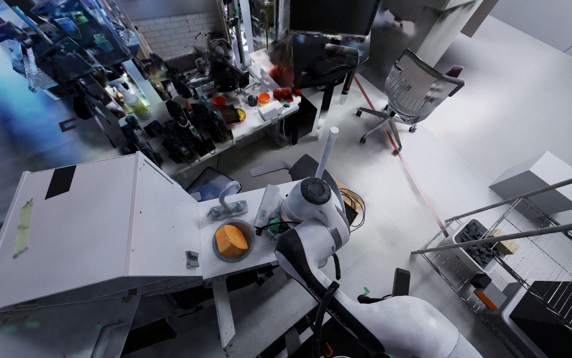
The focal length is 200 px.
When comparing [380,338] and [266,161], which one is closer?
[380,338]

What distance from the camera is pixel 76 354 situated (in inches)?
20.82

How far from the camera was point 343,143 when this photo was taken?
6.833ft

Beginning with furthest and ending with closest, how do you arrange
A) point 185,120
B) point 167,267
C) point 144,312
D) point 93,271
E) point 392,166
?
point 392,166
point 185,120
point 144,312
point 167,267
point 93,271

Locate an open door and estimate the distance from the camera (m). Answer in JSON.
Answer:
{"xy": [222, 305], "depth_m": 0.797}

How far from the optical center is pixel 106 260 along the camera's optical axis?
1.247 feet

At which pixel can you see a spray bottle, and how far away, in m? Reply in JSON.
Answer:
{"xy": [137, 105], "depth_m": 1.259}

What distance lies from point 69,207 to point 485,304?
2.22m

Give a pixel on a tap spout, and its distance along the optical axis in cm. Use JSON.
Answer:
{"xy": [227, 186], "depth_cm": 69.0}

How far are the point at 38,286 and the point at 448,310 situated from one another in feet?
6.97

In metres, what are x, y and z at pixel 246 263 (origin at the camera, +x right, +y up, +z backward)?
(-0.148, -0.314, -0.731)

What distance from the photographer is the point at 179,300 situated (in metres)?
1.03

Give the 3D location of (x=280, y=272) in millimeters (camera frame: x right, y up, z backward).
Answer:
(-45, -722, -1520)

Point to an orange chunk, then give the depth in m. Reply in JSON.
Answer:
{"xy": [232, 247], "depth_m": 0.715}

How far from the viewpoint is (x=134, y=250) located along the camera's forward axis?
15.72 inches

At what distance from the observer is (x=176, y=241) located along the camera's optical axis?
0.57 m

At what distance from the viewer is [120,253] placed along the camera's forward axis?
386mm

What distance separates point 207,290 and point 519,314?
5.966 feet

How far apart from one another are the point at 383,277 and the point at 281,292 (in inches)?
31.33

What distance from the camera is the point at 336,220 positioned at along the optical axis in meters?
0.43

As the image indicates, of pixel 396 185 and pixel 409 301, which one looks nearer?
pixel 409 301
